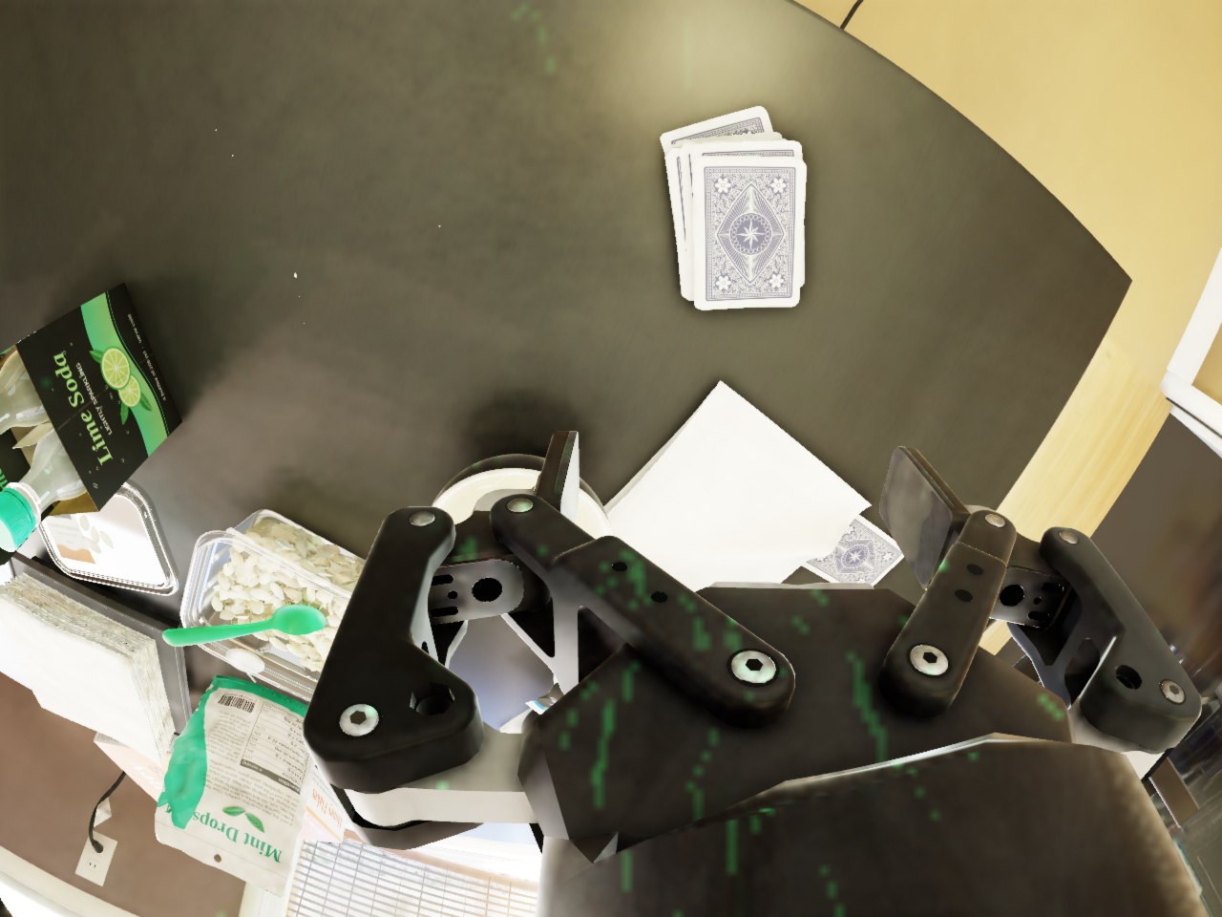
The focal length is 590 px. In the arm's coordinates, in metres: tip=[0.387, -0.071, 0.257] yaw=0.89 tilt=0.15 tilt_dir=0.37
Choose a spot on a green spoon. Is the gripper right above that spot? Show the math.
Green spoon: pixel (292, 615)
Where the gripper would land: (644, 279)
Gap right in the picture ~ -0.259 m
Gap up in the picture ~ -0.232 m
Picture right, in the arm's axes = (cos(yaw), sin(yaw)) = (cos(0.89), sin(0.89)) = (0.629, 0.777)
Picture up, in the arm's axes = (-sin(yaw), cos(yaw)) = (-0.777, 0.629)
Move = gap right * picture right + gap up * picture up = -0.259 * (0.629, 0.777) + (-0.232) * (-0.777, 0.629) = (0.017, -0.347) m
New position = tip + move = (0.387, -0.071) + (0.017, -0.347) = (0.404, -0.418) m
Length of the move = sqrt(0.017**2 + (-0.347)**2) = 0.347 m
Lined up (within 0.02 m)? 0.347 >= 0.02, so no
